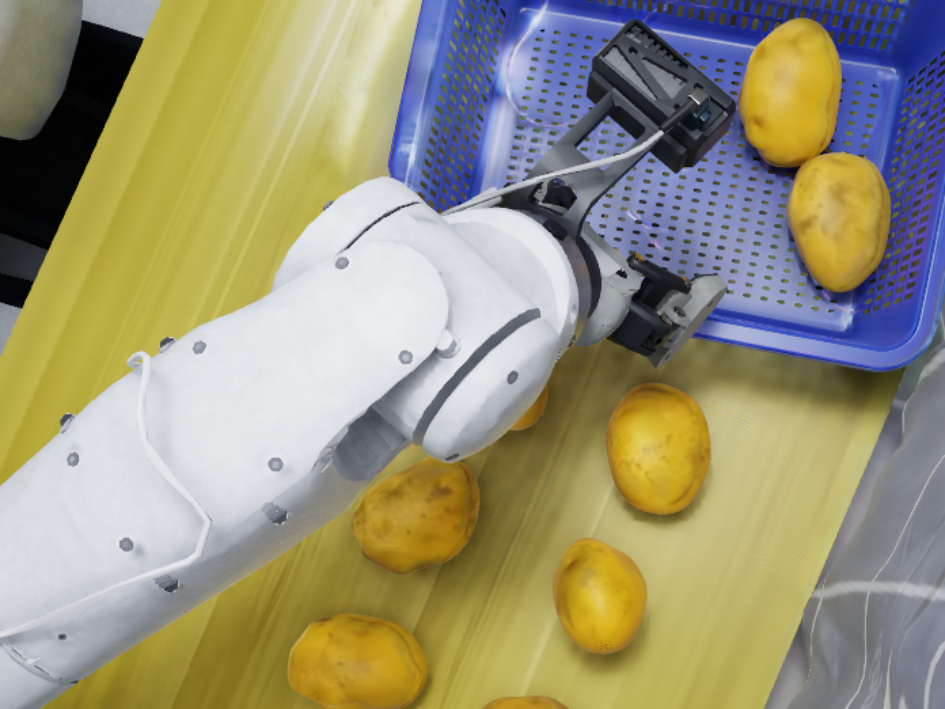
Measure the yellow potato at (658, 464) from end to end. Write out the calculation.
Physical size ≈ 8.8 cm
Endpoints: (658, 383), (658, 514)
Size in the image = 514 - 383 = 131 px
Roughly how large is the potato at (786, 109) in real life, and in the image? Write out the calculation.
Physical size ≈ 9.5 cm
Endpoints: (778, 166), (801, 17)
Size in the image = √((801 - 778)² + (166 - 17)²) = 151 px
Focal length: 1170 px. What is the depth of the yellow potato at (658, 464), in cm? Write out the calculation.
Distance = focal length · physical size / size in the image = 1170 · 8.8 / 131 = 78.6 cm
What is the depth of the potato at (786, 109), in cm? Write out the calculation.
Distance = focal length · physical size / size in the image = 1170 · 9.5 / 151 = 73.6 cm
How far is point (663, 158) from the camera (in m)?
0.565
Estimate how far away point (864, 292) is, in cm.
78.9
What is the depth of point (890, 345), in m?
0.697
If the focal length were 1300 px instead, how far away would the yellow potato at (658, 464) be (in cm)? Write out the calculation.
Distance = focal length · physical size / size in the image = 1300 · 8.8 / 131 = 87.3 cm
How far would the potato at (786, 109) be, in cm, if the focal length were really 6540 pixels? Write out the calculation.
Distance = focal length · physical size / size in the image = 6540 · 9.5 / 151 = 411.5 cm
